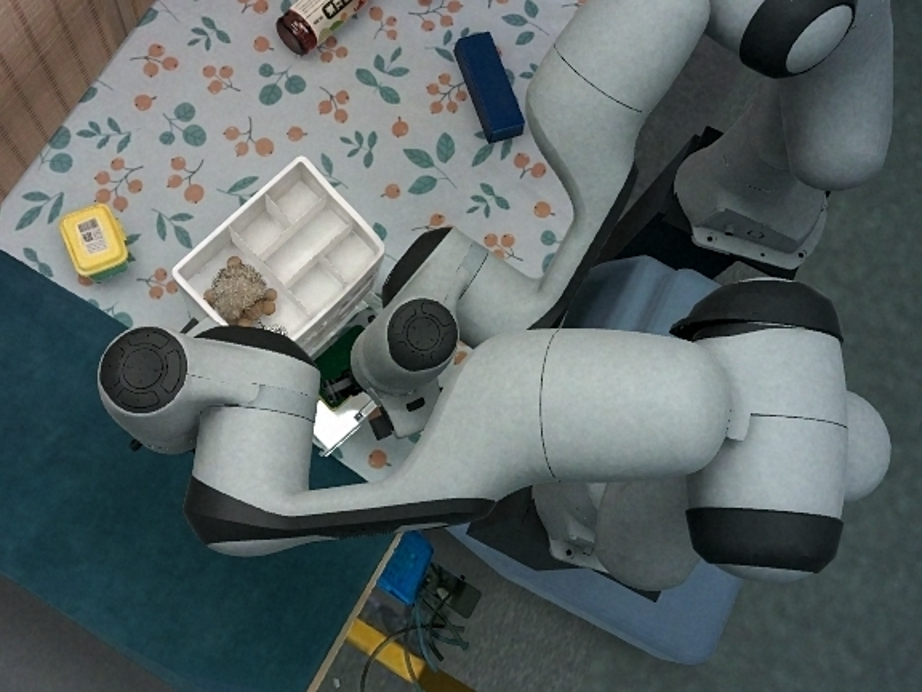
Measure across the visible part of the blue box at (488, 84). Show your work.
True span ~ 16.3 cm
Endpoints: (470, 35), (508, 137)
Span in the image = sqrt((508 - 470)**2 + (137 - 35)**2) = 109 px
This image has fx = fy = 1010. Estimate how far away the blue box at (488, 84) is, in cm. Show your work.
Distance = focal length * true span / span in the image = 1010 * 16.3 / 109 = 151.0 cm
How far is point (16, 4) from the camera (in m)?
1.62
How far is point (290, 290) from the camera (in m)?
1.24
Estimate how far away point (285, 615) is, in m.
1.33
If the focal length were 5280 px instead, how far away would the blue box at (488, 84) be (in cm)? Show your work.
Distance = focal length * true span / span in the image = 5280 * 16.3 / 109 = 789.6 cm
